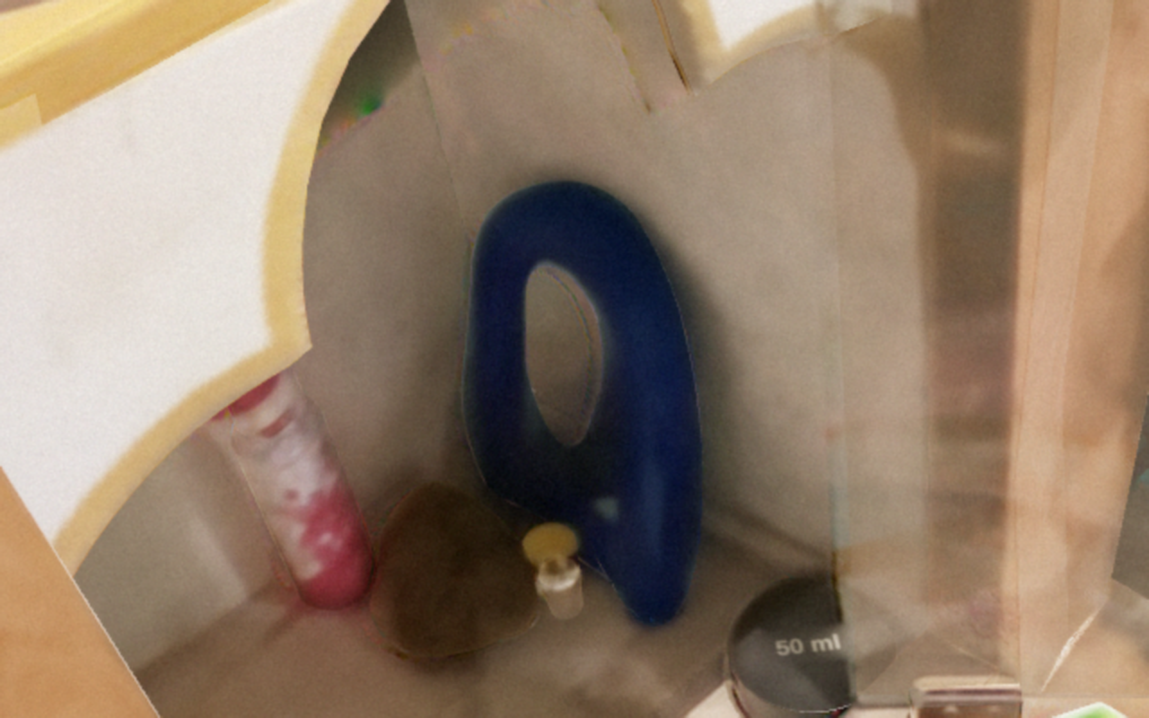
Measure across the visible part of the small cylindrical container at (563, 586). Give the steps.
Physical size ≈ 3.1 cm
Edges: (549, 556), (577, 615)
Size in the image = √((577 − 549)² + (615 − 556)²) = 65 px
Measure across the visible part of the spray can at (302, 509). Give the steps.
Physical size ≈ 4.2 cm
Edges: (267, 525), (351, 488)
Size in the image = √((351 − 267)² + (525 − 488)²) = 92 px
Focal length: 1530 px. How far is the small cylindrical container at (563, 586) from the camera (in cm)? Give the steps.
Depth = focal length × physical size ÷ size in the image = 1530 × 3.1 ÷ 65 = 73.0 cm
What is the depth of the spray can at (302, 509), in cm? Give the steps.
Depth = focal length × physical size ÷ size in the image = 1530 × 4.2 ÷ 92 = 69.8 cm
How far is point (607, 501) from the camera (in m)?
0.72
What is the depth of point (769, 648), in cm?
67.1
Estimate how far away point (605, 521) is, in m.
0.73
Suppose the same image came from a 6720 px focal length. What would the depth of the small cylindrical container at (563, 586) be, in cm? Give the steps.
Depth = focal length × physical size ÷ size in the image = 6720 × 3.1 ÷ 65 = 320.5 cm
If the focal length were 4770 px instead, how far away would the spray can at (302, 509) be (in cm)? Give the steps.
Depth = focal length × physical size ÷ size in the image = 4770 × 4.2 ÷ 92 = 217.8 cm
